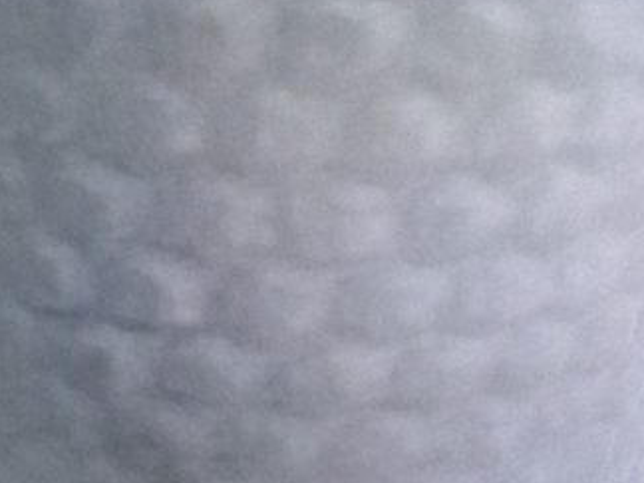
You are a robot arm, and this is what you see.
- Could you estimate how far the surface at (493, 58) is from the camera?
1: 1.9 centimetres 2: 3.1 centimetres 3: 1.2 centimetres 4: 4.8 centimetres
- 4: 4.8 centimetres
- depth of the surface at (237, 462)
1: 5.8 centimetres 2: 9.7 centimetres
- 1: 5.8 centimetres
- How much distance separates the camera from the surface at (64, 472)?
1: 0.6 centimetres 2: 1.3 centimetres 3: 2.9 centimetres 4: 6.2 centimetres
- 4: 6.2 centimetres
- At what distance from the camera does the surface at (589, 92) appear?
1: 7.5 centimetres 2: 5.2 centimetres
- 2: 5.2 centimetres
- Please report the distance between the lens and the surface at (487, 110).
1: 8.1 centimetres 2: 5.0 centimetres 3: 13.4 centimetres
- 2: 5.0 centimetres
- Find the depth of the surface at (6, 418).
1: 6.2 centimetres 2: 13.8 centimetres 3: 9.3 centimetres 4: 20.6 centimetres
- 1: 6.2 centimetres
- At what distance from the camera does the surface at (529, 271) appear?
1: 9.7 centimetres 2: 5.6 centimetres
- 2: 5.6 centimetres
